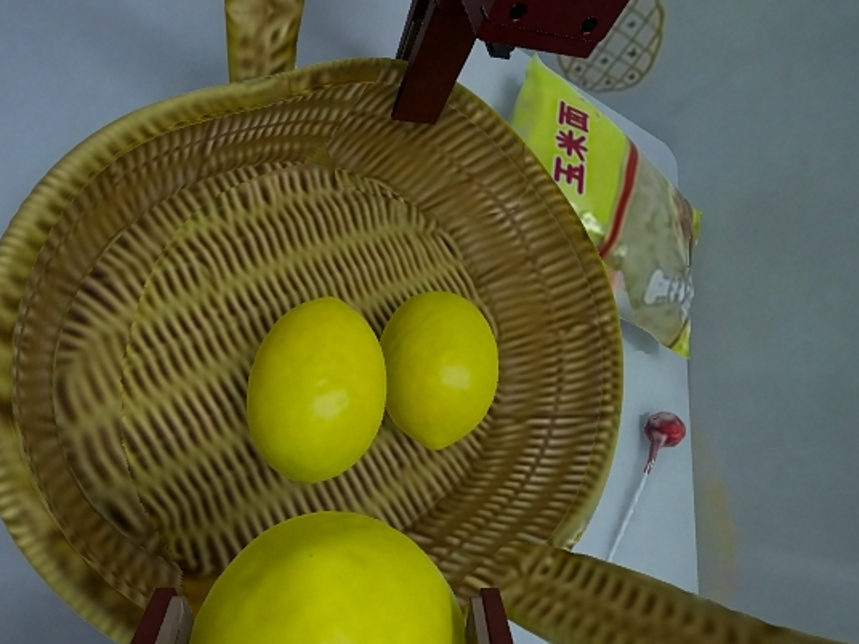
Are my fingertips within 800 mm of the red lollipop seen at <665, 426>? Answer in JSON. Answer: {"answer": true}
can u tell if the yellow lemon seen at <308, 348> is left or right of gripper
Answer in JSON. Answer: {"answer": "left"}
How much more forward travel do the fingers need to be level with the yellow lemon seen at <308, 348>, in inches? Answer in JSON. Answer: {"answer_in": 4.4}
